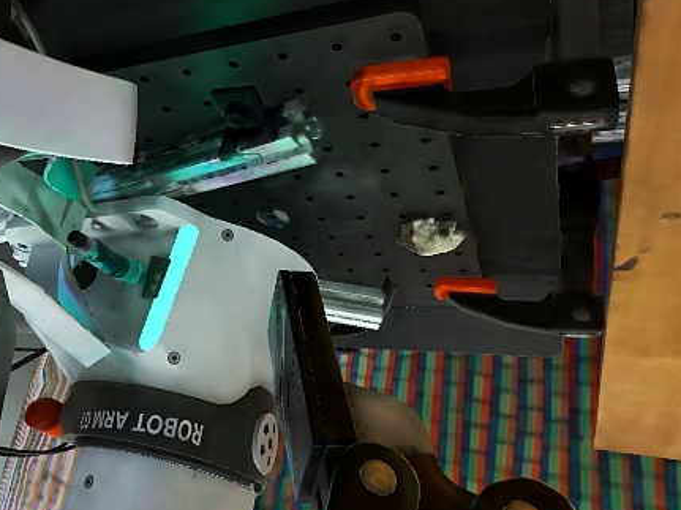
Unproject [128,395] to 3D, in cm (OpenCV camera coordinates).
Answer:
(-11.8, 7.9, 36.8)

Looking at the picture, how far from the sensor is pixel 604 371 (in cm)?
68.3

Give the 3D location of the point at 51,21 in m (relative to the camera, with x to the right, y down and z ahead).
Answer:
(-0.148, -0.122, 0.328)

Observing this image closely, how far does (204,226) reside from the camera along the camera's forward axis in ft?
1.305

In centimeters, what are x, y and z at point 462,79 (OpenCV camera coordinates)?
(5.3, -8.3, 35.1)

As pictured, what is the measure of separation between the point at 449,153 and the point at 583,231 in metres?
0.180

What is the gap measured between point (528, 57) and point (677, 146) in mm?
95

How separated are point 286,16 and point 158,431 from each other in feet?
0.718

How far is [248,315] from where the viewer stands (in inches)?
15.89

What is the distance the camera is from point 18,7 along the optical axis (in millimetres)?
281

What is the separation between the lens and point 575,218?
20.78 inches

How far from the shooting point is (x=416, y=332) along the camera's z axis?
0.663 meters

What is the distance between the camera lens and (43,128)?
0.803ft

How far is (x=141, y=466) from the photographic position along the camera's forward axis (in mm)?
354

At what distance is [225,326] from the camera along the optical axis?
393 millimetres
